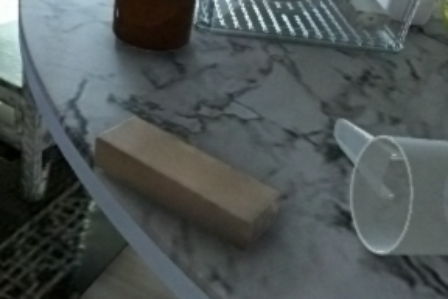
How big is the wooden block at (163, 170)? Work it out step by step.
Actual span ≈ 7.9 cm
Endpoints: (98, 135), (268, 226)
Apparent span = sqrt((268 - 98)^2 + (226 - 135)^2) = 193 px
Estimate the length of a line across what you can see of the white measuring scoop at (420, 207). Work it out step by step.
Actual span ≈ 4.4 cm
Endpoints: (412, 255), (432, 140)
Apparent span = sqrt((432 - 412)^2 + (255 - 140)^2) = 117 px
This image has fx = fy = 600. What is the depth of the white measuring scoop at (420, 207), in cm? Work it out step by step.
Distance = focal length * actual span / apparent span = 600 * 4.4 / 117 = 22.6 cm
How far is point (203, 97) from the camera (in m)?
0.32
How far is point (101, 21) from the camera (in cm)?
38.2
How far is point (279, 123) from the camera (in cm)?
31.1
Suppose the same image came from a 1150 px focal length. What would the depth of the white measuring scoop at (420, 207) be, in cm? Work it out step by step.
Distance = focal length * actual span / apparent span = 1150 * 4.4 / 117 = 43.2 cm
